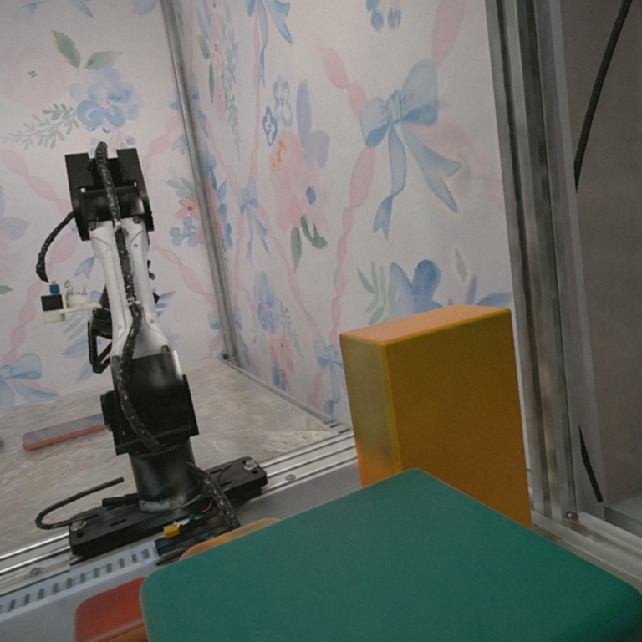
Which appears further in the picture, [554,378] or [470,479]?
[554,378]

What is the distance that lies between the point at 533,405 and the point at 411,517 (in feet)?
0.768

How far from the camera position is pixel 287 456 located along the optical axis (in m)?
0.651

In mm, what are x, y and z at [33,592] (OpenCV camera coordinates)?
(-248, 234, 450)

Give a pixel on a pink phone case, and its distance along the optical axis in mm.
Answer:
(42, 441), 829 mm

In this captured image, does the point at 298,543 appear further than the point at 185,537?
No

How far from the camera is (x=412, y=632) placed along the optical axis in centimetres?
17.6

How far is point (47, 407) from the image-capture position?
3.577 feet

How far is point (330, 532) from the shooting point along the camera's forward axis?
24.3cm

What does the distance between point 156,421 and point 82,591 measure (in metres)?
0.161

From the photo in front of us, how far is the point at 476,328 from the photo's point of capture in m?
0.354

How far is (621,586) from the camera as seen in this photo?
18.2 centimetres

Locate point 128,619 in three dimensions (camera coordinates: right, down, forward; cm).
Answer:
(-11.8, 18.2, 31.9)

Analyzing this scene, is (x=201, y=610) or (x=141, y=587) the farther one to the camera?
(x=141, y=587)

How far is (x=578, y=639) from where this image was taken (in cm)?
16.6

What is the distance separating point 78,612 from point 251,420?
471 millimetres

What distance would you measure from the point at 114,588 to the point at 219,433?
42.0 cm

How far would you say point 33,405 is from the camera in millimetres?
1125
